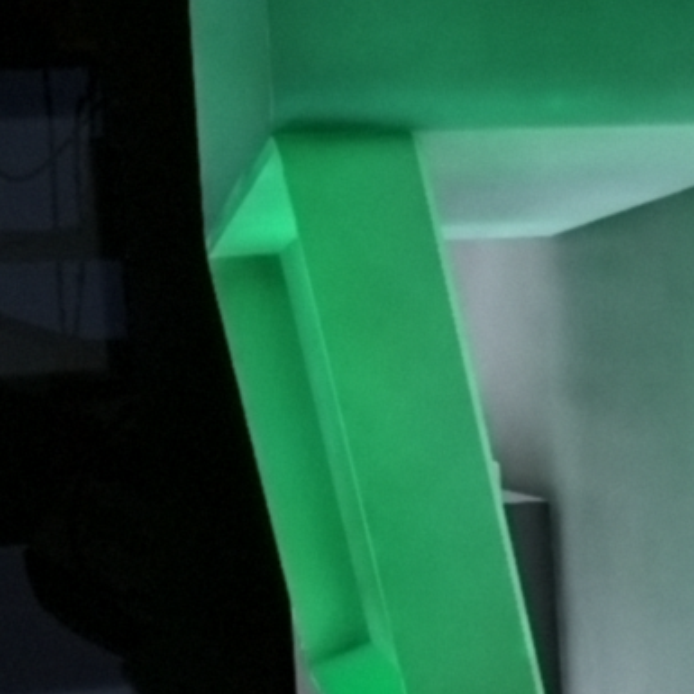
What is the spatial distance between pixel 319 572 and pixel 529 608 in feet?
0.159

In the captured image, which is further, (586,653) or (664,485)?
(586,653)

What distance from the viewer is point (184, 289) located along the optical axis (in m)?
0.421

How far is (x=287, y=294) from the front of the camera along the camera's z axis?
0.282 meters

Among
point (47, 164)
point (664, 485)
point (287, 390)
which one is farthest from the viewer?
point (47, 164)

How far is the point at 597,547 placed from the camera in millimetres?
273

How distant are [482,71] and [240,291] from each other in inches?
5.47

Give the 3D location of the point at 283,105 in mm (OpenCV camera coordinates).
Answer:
(-6, -24, 146)

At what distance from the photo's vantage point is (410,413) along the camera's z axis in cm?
14.8

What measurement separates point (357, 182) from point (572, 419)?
14.9 centimetres

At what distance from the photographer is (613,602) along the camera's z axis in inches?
10.43

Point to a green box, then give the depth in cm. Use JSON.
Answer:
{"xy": [420, 98], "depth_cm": 14.8}

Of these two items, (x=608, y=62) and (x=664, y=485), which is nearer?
(x=608, y=62)

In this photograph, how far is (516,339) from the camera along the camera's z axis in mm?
326

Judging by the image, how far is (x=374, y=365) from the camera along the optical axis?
147mm

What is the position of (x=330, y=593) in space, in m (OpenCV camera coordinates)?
(-0.003, 0.049, 0.283)

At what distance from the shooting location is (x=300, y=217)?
0.146 meters

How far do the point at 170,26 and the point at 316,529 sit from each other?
0.648 ft
